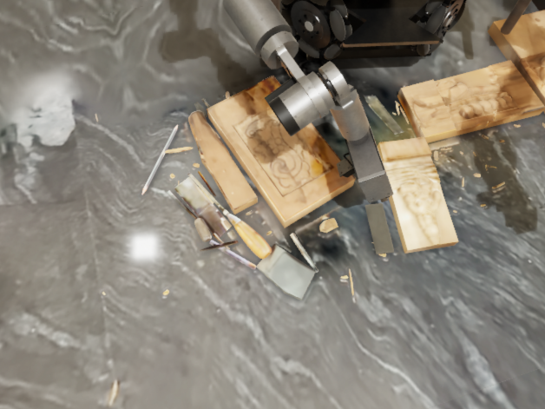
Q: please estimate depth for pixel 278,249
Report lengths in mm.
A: About 825 millimetres.
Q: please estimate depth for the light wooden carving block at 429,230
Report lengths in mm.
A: About 818 millimetres.
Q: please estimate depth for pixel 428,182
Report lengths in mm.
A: About 855 millimetres.
